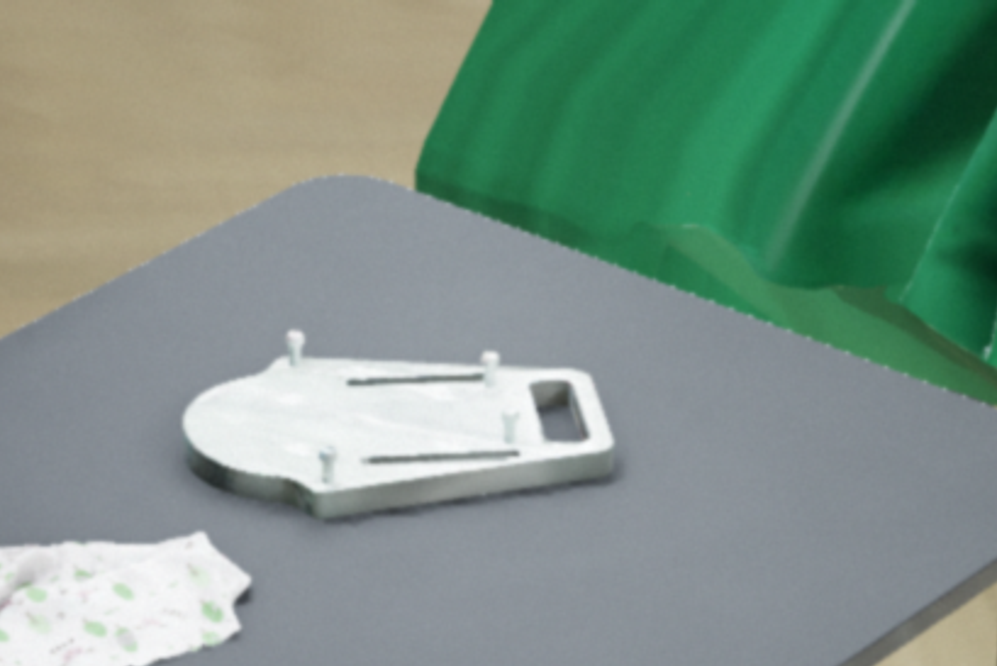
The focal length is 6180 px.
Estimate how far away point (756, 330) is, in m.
4.285
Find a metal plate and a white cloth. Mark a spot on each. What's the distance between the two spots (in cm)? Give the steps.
Metal plate: pixel (442, 413), depth ≈ 411.5 cm
White cloth: pixel (115, 611), depth ≈ 388.2 cm
Offset across the image ≈ 23.3 cm
Depth offset = 411.5 − 388.2 = 23.3 cm
Distance = √(offset across the image² + depth offset²) = √(23.3² + 23.3²) = 33.0 cm
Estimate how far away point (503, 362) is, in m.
4.227
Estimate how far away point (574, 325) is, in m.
4.279
